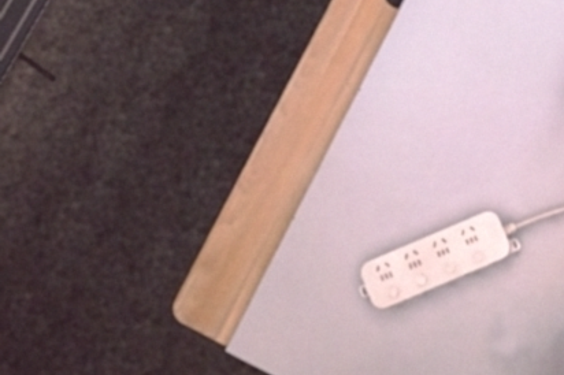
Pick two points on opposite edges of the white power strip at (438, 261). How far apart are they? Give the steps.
Real span ≈ 6.8 cm
Edge pixels: (428, 236), (447, 283)
Span in the image = sqrt((447 - 428)^2 + (283 - 236)^2) = 51 px
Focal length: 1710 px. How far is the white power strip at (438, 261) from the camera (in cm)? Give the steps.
Distance = focal length * real span / span in the image = 1710 * 6.8 / 51 = 228.0 cm
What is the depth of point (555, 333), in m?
2.336
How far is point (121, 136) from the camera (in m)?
3.058
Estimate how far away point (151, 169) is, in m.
3.045
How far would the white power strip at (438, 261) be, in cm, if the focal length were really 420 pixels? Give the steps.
Distance = focal length * real span / span in the image = 420 * 6.8 / 51 = 56.0 cm
